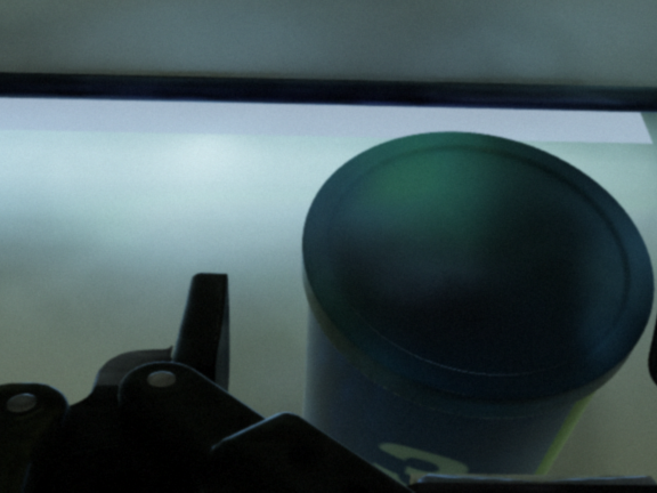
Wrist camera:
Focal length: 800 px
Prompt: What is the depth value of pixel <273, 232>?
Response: 18.4 inches

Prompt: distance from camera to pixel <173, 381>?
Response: 4.4 inches

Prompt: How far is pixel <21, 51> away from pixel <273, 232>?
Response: 7.2 inches

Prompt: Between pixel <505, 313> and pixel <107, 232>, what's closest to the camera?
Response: Pixel <505, 313>

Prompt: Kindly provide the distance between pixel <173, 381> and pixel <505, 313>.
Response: 3.4 inches

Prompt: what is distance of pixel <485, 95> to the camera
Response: 19.1 inches

